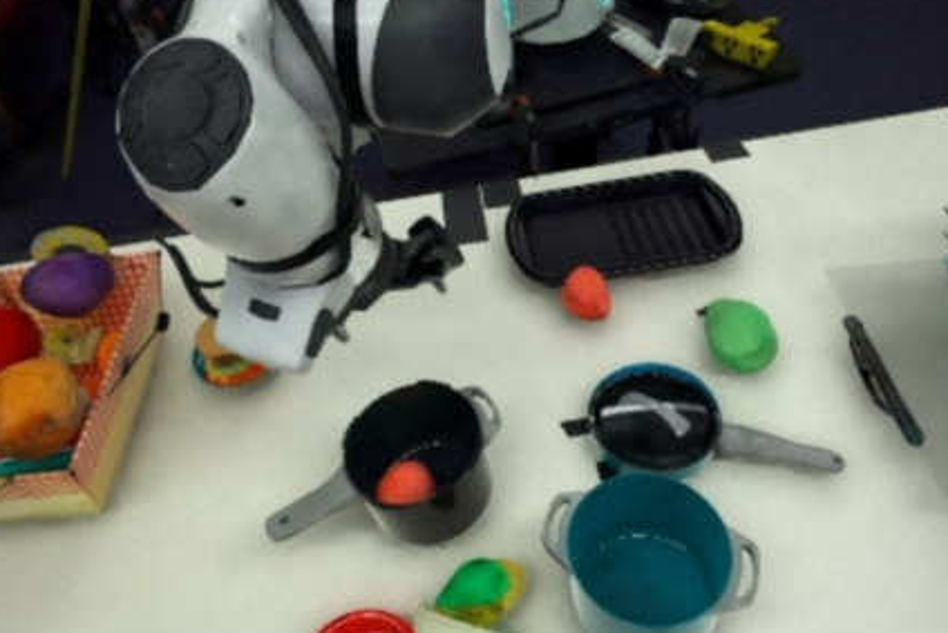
Input: How wide is the teal pot @ (645, 567)? Give it in inches.
Output: 4.8 inches.
Input: what is distance between the black pot @ (466, 432) and the teal pot @ (645, 567)
Give it in inches.
Output: 7.2 inches.
Input: Determine the distance from the black tray @ (600, 229) to the pan lid @ (642, 439). Give it in inches.
Output: 12.3 inches.
